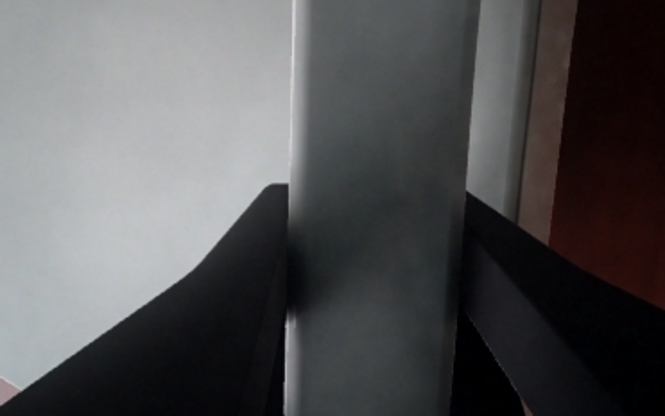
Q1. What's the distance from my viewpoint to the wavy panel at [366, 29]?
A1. around 7.6 centimeters

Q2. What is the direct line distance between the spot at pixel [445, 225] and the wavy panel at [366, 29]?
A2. around 2.1 centimeters

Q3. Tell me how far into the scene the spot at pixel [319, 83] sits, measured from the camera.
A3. around 7.8 centimeters

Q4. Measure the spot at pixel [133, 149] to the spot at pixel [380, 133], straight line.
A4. around 12.4 centimeters

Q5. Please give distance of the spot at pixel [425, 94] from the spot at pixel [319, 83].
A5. around 1.0 centimeters

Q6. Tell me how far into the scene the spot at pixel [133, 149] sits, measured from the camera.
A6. around 19.1 centimeters

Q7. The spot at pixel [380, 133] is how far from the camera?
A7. around 8.0 centimeters

